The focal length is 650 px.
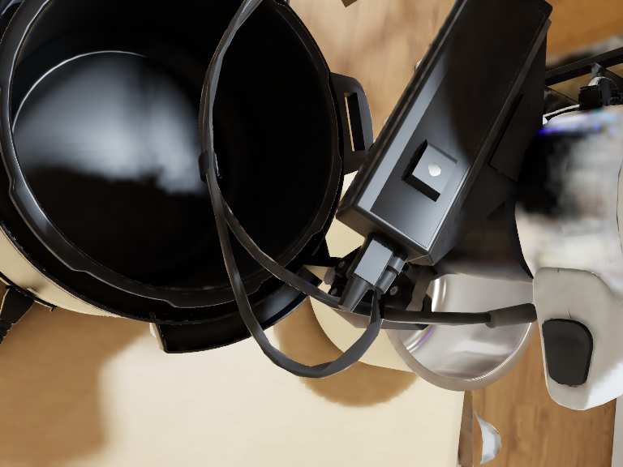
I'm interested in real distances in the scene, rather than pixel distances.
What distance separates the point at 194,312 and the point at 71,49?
257mm

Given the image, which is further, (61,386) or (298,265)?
(61,386)

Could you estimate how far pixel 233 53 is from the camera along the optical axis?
0.56 m

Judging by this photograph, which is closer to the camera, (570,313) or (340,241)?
(570,313)

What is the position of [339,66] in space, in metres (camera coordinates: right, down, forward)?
(0.075, -0.451, 1.755)

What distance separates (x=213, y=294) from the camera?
0.45m

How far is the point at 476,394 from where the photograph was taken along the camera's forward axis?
6.346 ft

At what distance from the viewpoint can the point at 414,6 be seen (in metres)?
1.91

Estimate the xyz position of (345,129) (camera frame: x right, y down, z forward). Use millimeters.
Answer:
(28, -85, 530)

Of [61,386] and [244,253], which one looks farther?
[61,386]

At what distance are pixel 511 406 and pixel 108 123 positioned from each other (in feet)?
5.78

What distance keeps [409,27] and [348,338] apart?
55.16 inches

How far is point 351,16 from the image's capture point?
178.8cm

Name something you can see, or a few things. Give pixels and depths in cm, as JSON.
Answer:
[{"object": "white crescent-shaped scrap", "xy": [489, 452], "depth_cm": 122.7}]

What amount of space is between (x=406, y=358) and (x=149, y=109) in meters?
0.34

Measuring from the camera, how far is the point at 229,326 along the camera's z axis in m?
0.48

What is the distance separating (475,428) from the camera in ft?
6.31

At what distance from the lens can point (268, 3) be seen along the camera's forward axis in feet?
1.59
